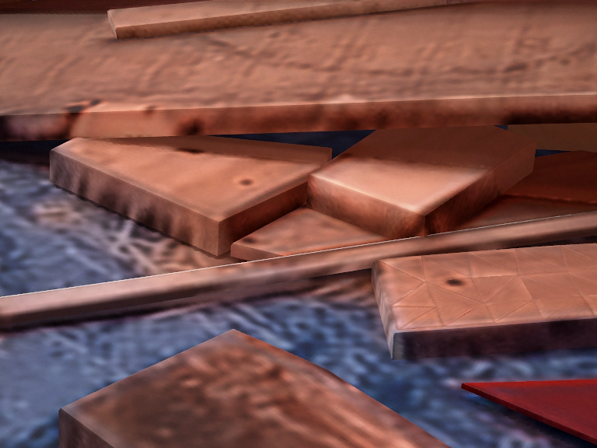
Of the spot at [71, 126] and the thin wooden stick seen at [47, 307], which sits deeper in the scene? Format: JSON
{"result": "spot at [71, 126]"}
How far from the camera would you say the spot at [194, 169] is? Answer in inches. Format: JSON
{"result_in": 17.8}
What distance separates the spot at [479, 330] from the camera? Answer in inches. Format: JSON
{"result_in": 15.8}
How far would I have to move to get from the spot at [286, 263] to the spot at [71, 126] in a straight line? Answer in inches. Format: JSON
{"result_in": 3.2}
